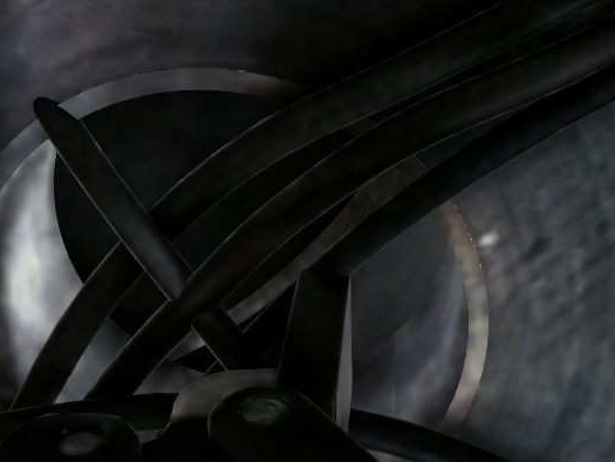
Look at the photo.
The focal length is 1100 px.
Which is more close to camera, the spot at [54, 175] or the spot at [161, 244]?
The spot at [161, 244]
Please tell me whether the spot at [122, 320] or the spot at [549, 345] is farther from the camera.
The spot at [122, 320]
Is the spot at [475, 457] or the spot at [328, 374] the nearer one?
The spot at [328, 374]
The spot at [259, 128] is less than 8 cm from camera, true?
No
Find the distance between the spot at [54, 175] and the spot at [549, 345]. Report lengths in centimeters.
10.8 cm
